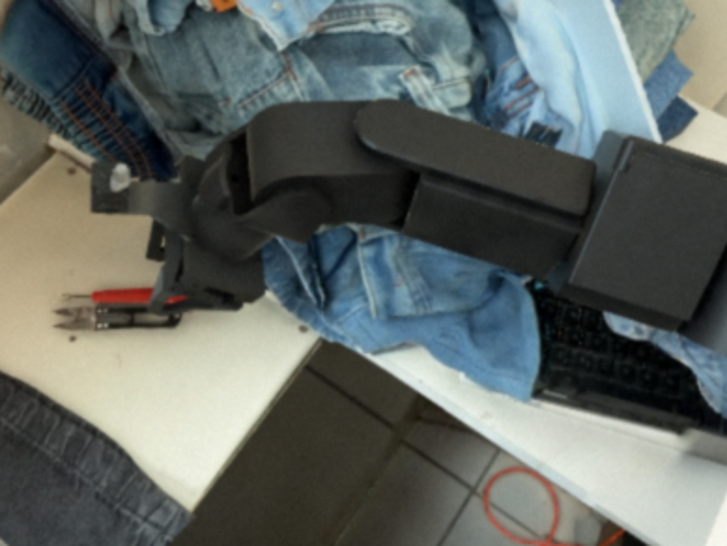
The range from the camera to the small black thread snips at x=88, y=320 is 26.9 in.
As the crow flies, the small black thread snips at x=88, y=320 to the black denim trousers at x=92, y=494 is 5.8 in.
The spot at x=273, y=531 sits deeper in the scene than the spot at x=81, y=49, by 28.1 in.
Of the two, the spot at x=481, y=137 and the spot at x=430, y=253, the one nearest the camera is the spot at x=481, y=137.
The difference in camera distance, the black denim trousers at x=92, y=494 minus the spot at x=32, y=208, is -4.8 in.
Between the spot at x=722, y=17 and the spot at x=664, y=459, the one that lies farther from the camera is the spot at x=722, y=17.
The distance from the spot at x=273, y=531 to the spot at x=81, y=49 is 36.5 in.
